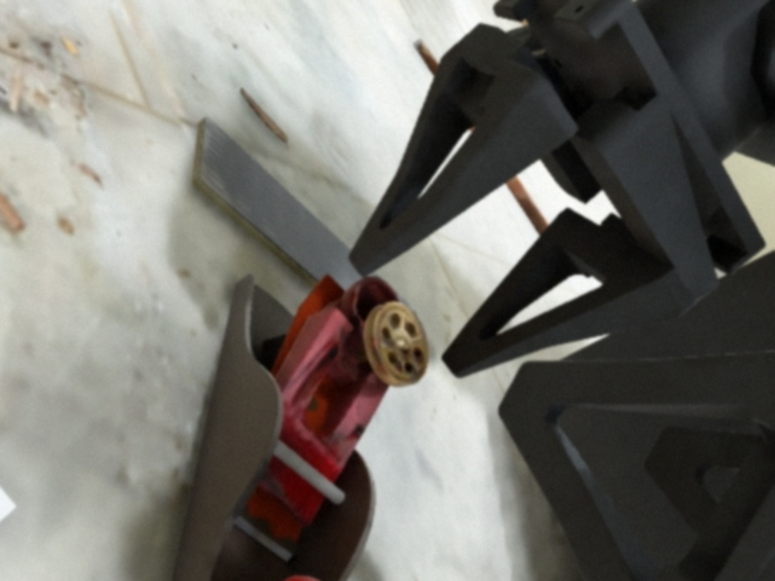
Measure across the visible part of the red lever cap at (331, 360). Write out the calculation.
True size ≈ 3.8 cm
Edges: (299, 333), (380, 401)
Apparent size = √((380 − 299)² + (401 − 333)²) = 106 px
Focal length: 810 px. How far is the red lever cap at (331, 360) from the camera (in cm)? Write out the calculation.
Distance from the camera = focal length × true size / apparent size = 810 × 3.8 / 106 = 29.0 cm
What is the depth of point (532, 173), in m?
1.08
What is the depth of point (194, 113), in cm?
37.3
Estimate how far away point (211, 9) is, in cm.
44.9
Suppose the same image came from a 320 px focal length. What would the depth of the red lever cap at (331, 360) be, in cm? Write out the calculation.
Distance from the camera = focal length × true size / apparent size = 320 × 3.8 / 106 = 11.5 cm
